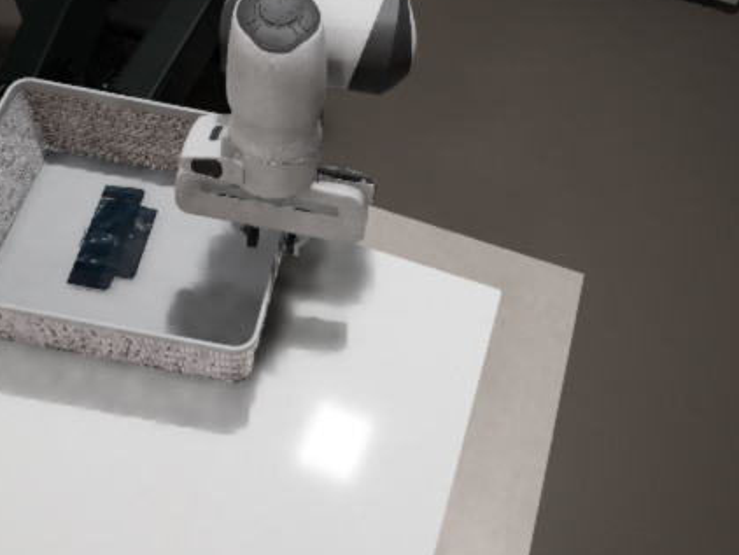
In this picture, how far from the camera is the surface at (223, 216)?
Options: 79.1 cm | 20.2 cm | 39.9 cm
79.1 cm

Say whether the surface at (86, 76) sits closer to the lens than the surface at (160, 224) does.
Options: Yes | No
No

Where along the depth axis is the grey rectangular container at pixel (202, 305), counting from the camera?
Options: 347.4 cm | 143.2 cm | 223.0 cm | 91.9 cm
91.9 cm

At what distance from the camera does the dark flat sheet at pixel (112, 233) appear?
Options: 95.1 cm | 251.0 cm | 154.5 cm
95.1 cm

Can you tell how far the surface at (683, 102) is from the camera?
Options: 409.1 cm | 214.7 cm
214.7 cm

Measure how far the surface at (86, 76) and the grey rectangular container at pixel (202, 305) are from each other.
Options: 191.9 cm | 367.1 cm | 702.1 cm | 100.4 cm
100.4 cm

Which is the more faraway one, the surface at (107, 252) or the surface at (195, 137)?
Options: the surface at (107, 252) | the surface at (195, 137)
the surface at (107, 252)

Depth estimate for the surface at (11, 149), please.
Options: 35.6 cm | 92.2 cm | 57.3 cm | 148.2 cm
92.2 cm

